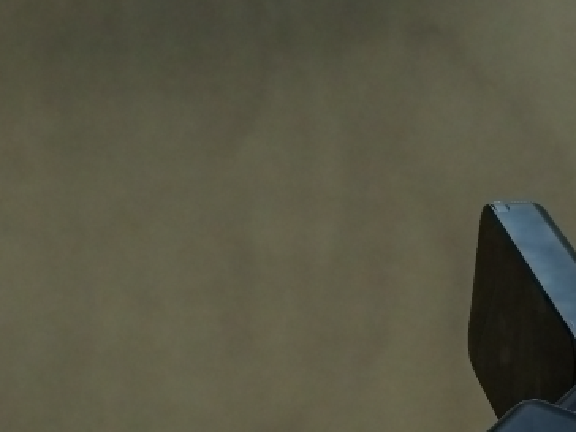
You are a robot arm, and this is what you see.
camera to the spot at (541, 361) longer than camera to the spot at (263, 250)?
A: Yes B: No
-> B: No
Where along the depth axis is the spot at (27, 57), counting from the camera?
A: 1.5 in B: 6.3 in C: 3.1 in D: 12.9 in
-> D: 12.9 in
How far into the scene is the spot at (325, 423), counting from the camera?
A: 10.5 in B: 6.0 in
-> A: 10.5 in
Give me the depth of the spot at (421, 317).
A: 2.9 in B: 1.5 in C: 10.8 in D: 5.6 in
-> C: 10.8 in
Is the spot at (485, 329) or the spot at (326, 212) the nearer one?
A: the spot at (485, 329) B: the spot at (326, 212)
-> A: the spot at (485, 329)
